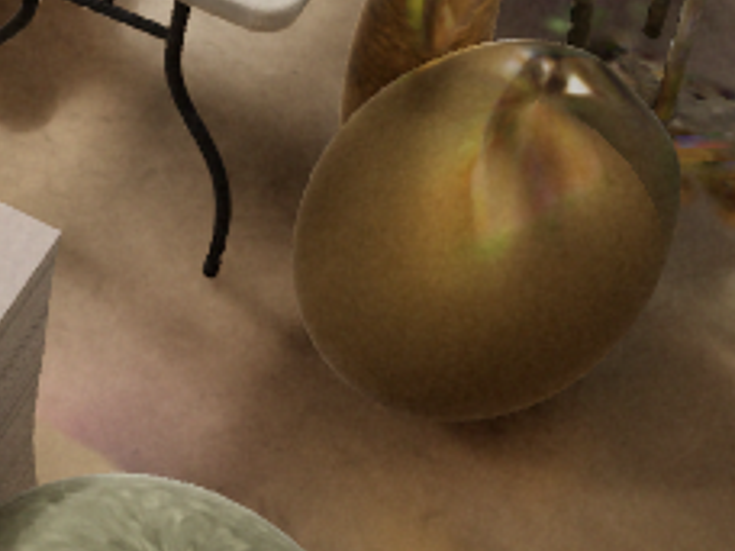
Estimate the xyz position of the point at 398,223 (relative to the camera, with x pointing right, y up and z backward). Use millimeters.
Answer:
(40, 67, -2734)

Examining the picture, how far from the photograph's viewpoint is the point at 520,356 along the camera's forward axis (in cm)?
278.8

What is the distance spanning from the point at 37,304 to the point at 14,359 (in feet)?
0.183

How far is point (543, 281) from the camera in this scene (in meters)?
2.740

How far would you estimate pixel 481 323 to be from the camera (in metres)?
2.743

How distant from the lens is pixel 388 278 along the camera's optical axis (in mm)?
2742

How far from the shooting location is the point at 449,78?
282.9 centimetres

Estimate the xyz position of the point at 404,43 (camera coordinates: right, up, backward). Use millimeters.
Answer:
(52, 326, -2936)

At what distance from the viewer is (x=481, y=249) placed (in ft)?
8.902

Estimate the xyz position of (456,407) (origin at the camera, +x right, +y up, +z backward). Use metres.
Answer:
(0.118, -0.178, -2.861)

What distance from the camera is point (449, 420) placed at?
9.644 feet

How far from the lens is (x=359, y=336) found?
9.175 ft

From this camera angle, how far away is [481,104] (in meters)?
2.781
